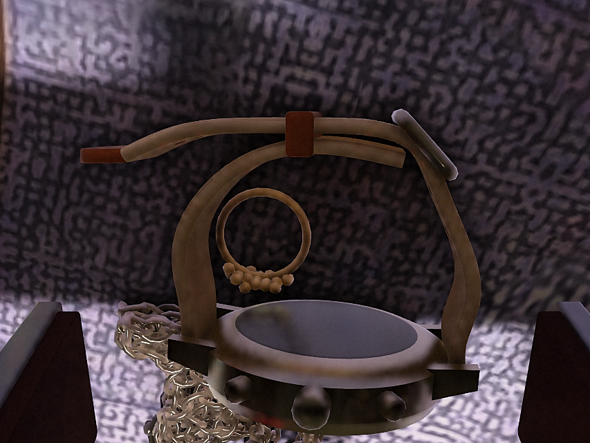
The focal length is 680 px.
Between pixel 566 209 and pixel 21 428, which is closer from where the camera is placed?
pixel 21 428

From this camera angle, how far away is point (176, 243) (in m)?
0.115

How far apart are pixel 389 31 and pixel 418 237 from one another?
4.0 centimetres

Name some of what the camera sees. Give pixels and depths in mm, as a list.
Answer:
- wristwatch (252,365): 107 mm
- gold ring (261,277): 138 mm

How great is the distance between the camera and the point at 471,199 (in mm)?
130

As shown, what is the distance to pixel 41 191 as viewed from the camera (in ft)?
0.454

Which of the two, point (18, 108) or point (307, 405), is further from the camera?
point (18, 108)

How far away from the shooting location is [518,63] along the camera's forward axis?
0.388 ft

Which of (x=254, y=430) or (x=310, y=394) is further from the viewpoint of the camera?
(x=254, y=430)

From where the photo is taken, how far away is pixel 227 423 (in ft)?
0.519

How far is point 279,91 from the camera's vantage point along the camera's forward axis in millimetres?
125

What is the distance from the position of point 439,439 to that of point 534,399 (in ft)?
0.209

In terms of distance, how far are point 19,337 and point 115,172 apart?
51 millimetres

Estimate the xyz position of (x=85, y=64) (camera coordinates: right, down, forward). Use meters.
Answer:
(-0.039, -0.029, 0.127)

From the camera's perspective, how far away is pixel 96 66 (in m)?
0.127

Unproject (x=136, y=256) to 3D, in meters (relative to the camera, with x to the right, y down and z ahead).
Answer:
(-0.033, 0.007, 0.142)

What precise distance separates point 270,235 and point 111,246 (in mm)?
33

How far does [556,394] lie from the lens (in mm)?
93
